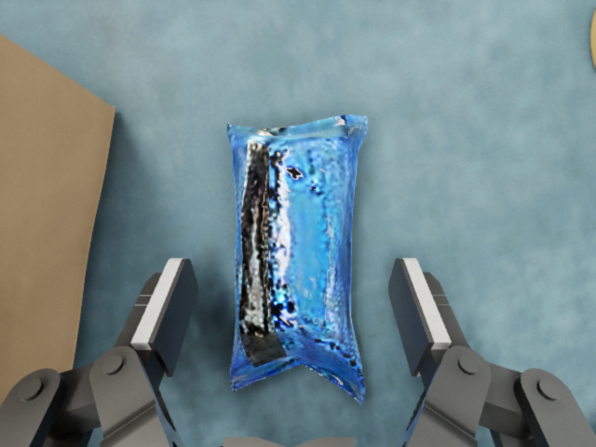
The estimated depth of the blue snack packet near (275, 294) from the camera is 11.4 cm.
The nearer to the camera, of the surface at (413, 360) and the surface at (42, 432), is the surface at (42, 432).
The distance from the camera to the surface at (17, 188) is 10.3 cm.
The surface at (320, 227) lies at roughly 11.4 cm from the camera.
